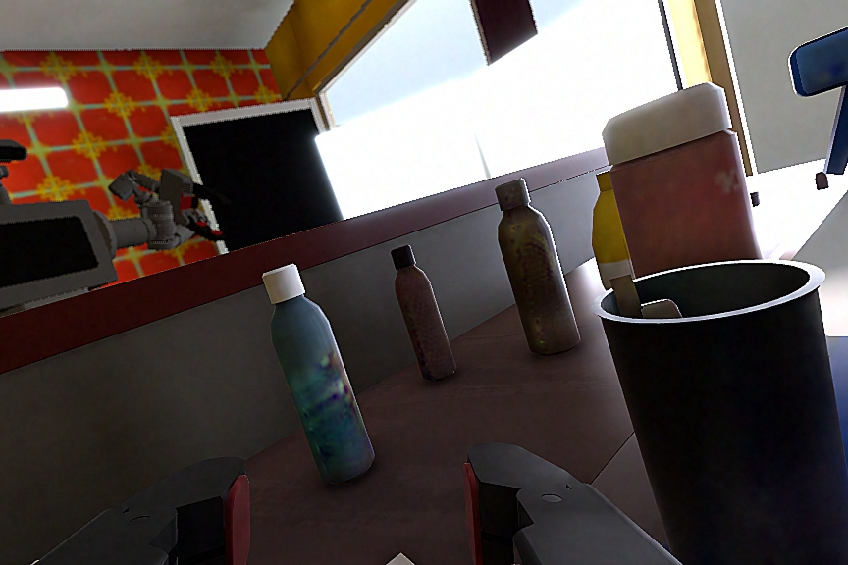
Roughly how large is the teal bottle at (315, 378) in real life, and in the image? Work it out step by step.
True size: about 14.4 cm
Edge pixels: (288, 299), (352, 480)
Apparent size = sqrt((352 - 288)^2 + (480 - 299)^2) = 192 px
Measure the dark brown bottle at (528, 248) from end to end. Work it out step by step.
True size: about 17.8 cm
Edge pixels: (509, 182), (558, 353)
Apparent size = sqrt((558 - 509)^2 + (353 - 182)^2) = 178 px
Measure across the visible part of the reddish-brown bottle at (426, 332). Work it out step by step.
True size: about 14.9 cm
Edge pixels: (399, 247), (442, 379)
Apparent size = sqrt((442 - 399)^2 + (379 - 247)^2) = 139 px
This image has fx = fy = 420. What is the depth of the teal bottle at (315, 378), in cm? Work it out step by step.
Depth = focal length * true size / apparent size = 420 * 14.4 / 192 = 31.5 cm
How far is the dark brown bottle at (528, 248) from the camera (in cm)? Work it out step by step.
Depth = focal length * true size / apparent size = 420 * 17.8 / 178 = 42.0 cm
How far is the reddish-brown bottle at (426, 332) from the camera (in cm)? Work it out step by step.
Depth = focal length * true size / apparent size = 420 * 14.9 / 139 = 45.0 cm
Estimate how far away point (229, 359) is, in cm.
42.0
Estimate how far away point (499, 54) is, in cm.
71.5
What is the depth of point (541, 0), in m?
0.803
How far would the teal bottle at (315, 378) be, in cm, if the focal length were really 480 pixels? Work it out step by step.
Depth = focal length * true size / apparent size = 480 * 14.4 / 192 = 36.0 cm
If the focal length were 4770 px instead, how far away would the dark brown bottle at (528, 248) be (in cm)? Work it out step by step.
Depth = focal length * true size / apparent size = 4770 * 17.8 / 178 = 477.0 cm
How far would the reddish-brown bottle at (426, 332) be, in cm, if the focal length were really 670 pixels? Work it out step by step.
Depth = focal length * true size / apparent size = 670 * 14.9 / 139 = 71.8 cm
